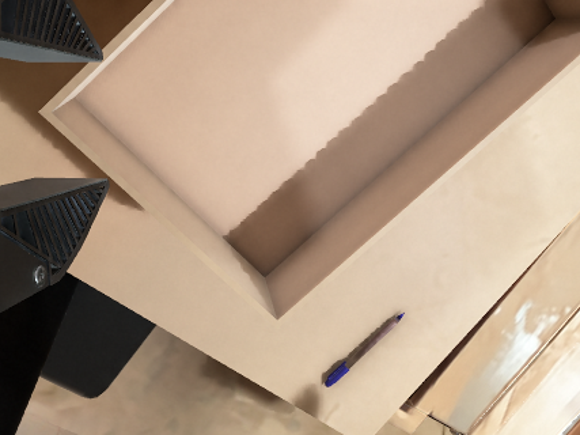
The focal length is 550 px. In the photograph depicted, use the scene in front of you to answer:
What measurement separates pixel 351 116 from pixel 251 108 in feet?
0.28

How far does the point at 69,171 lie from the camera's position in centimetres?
55.3

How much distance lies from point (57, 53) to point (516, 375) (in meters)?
0.76

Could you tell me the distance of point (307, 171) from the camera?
19.06 inches

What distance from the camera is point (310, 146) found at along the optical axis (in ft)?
1.56

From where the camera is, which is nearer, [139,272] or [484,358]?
[139,272]

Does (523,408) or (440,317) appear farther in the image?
(523,408)

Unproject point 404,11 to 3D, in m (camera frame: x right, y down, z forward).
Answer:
(0.094, -0.169, 0.453)

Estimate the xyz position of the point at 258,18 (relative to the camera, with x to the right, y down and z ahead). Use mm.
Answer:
(-25, -157, 436)

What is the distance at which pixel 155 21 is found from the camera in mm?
424

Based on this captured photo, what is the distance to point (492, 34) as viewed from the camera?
1.548 feet

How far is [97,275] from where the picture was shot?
59.3 centimetres

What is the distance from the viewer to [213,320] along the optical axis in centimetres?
63.5

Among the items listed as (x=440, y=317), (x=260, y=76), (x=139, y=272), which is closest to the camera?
(x=260, y=76)

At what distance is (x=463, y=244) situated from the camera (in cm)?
65.8

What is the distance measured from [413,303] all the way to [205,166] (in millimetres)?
337

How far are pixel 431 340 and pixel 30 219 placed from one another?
2.044ft
